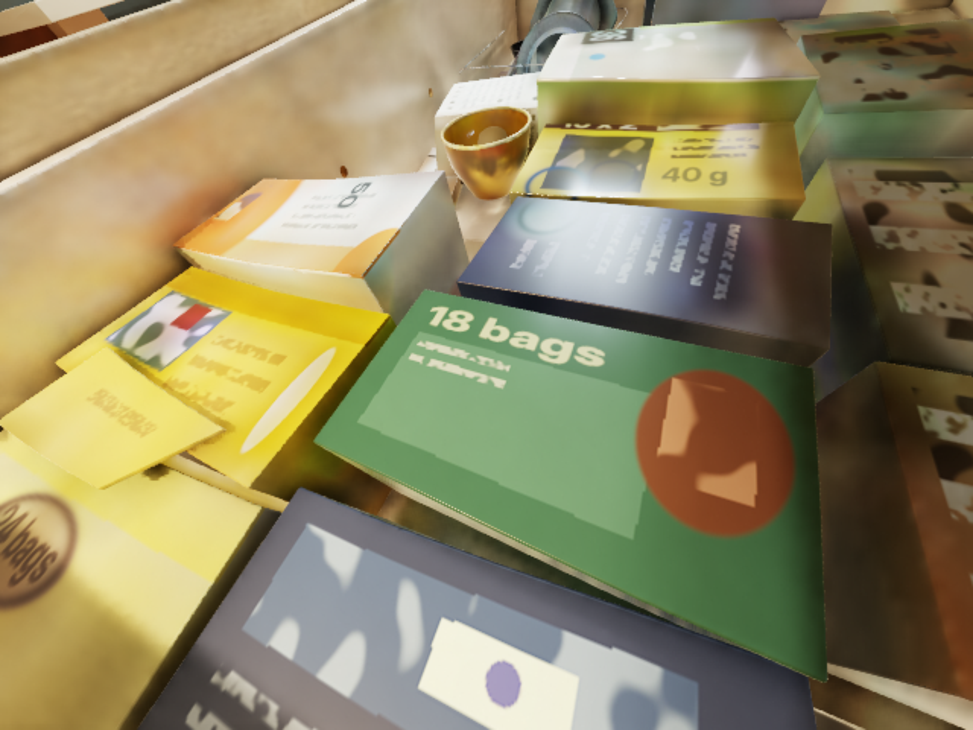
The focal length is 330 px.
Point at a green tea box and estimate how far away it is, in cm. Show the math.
Pixel: (551, 460)
Opposite edges: (565, 572), (659, 337)
Size in the image = √((659 - 565)² + (572 - 337)²) = 253 px
Real size ≈ 7.1 cm
Depth = focal length × real size / size in the image = 330 × 7.1 / 253 = 9.3 cm
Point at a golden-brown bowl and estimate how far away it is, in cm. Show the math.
Pixel: (485, 172)
Opposite edges: (486, 108), (486, 200)
Size in the image = 200 - 108 = 92 px
Real size ≈ 7.5 cm
Depth = focal length × real size / size in the image = 330 × 7.5 / 92 = 26.9 cm
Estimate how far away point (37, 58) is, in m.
0.13
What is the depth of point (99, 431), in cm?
10.7
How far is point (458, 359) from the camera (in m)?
0.11
